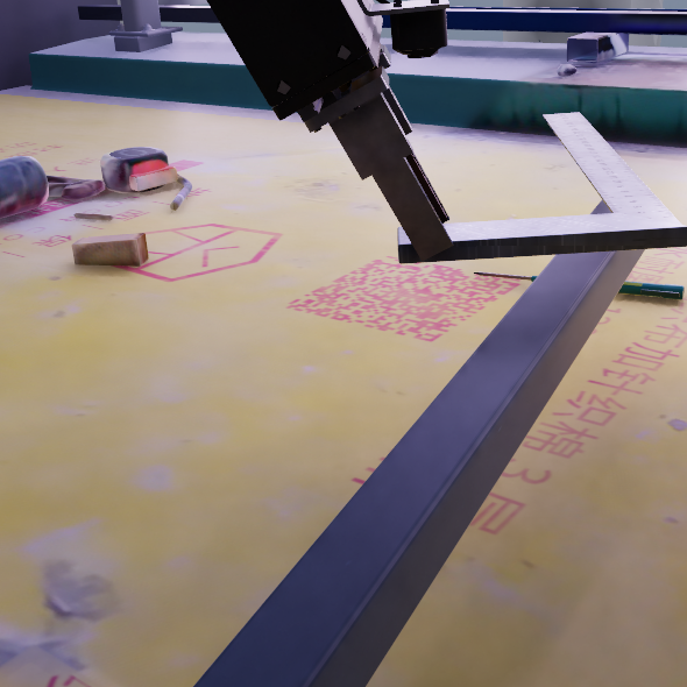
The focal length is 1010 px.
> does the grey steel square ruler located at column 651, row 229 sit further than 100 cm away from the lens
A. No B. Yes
A.
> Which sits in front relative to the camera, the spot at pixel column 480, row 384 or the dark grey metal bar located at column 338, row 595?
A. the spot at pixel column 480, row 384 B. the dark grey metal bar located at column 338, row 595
B.
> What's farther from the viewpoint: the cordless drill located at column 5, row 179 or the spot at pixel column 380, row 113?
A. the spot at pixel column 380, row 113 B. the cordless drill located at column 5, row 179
B.
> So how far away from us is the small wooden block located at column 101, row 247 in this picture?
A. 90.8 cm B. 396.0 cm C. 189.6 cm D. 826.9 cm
A.
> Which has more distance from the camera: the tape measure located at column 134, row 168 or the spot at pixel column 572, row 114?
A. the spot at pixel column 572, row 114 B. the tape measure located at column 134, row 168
B.
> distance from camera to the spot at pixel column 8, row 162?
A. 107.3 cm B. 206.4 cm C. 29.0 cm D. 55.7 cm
A.
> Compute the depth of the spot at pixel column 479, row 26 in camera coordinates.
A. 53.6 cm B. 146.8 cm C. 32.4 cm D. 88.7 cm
B.
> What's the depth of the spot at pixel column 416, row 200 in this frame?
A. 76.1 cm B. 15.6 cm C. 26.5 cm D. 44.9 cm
D.
